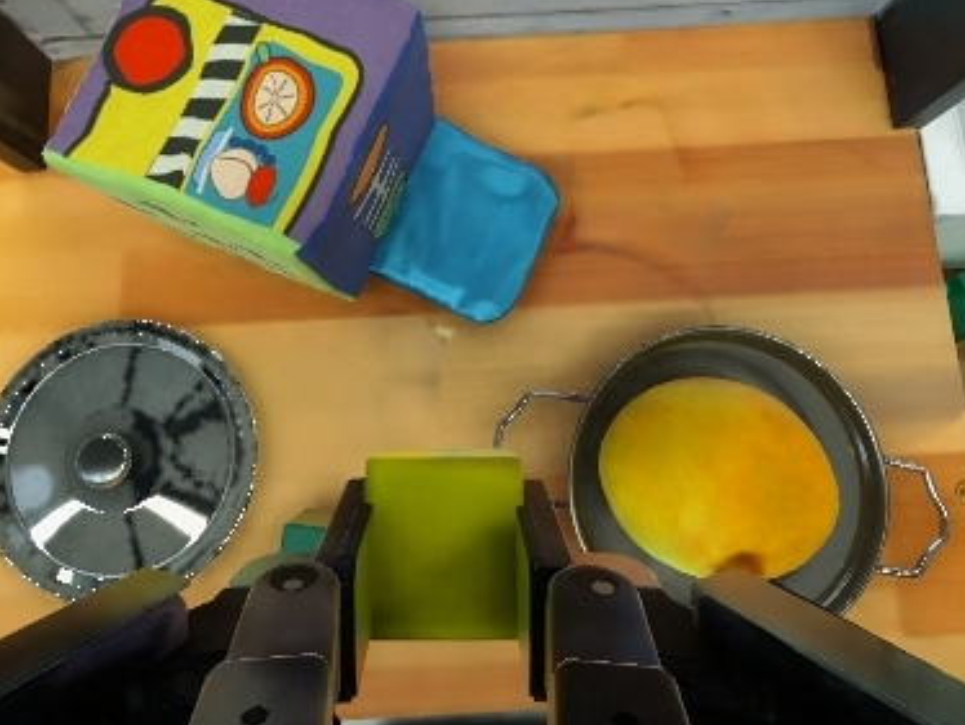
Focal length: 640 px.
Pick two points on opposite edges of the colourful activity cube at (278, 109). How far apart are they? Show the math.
Physical size ~ 14.9 cm
Edge pixels: (107, 33), (548, 229)
Apparent size = sqrt((548 - 107)**2 + (229 - 33)**2) = 483 px
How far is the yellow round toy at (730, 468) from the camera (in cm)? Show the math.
Physical size ~ 5.8 cm
Edge pixels: (647, 552), (789, 410)
Apparent size = sqrt((789 - 647)**2 + (552 - 410)**2) = 201 px
Distance = focal length * physical size / apparent size = 640 * 5.8 / 201 = 18.5 cm
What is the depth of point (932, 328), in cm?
23.8
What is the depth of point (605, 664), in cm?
6.3
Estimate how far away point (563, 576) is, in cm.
8.7
